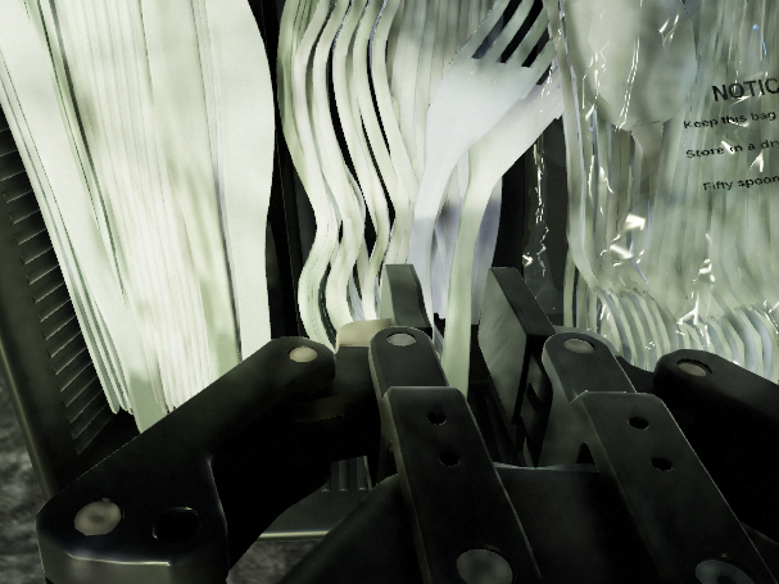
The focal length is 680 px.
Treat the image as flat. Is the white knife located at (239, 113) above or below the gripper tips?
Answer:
above
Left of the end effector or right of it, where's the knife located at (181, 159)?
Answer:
left
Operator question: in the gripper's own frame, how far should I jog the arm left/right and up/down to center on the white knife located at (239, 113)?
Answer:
58 mm left, 36 mm up
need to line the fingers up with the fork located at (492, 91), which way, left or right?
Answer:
right
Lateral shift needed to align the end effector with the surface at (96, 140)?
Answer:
103 mm left
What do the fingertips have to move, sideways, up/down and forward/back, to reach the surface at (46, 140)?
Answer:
118 mm left, 28 mm up, 54 mm forward
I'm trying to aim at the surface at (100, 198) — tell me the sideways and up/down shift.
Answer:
106 mm left, 8 mm up
